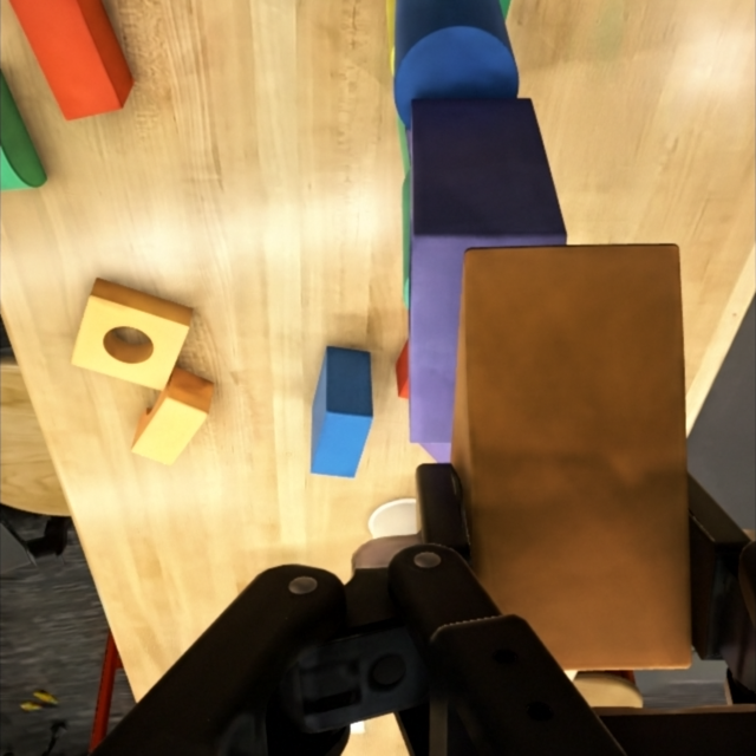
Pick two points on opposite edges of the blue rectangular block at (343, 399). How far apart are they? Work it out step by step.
True size ~ 10.5 cm
Endpoints: (335, 475), (350, 348)
Size in the image = sqrt((350 - 335)**2 + (475 - 348)**2) = 128 px
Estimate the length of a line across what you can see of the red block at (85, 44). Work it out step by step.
True size ~ 5.0 cm
Endpoints: (40, 66), (114, 31)
Size in the image = sqrt((114 - 40)**2 + (66 - 31)**2) = 82 px
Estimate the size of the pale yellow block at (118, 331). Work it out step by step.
True size ~ 7.5 cm
Endpoints: (82, 320), (180, 350)
Size in the image = sqrt((180 - 82)**2 + (350 - 320)**2) = 102 px
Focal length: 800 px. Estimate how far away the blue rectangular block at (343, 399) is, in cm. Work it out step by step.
Depth = focal length * true size / size in the image = 800 * 10.5 / 128 = 65.6 cm
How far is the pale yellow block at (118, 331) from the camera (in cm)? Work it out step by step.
Depth = focal length * true size / size in the image = 800 * 7.5 / 102 = 58.8 cm
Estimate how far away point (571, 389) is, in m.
0.137
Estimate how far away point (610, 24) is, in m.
0.489
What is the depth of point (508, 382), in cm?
13.7
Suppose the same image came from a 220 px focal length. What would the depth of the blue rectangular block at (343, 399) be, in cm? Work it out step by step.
Depth = focal length * true size / size in the image = 220 * 10.5 / 128 = 18.0 cm
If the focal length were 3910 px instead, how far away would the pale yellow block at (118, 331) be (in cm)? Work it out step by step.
Depth = focal length * true size / size in the image = 3910 * 7.5 / 102 = 287.5 cm
